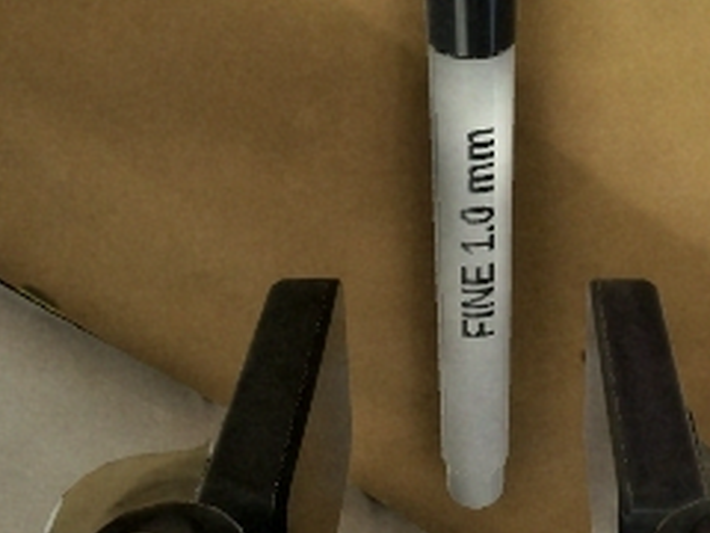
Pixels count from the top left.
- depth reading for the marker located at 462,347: 20 centimeters
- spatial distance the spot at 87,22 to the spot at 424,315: 7 centimeters
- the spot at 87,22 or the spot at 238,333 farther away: the spot at 238,333
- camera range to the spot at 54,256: 21 centimeters
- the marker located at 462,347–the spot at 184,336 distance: 5 centimeters
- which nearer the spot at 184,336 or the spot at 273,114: the spot at 273,114
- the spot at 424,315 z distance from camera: 21 centimeters
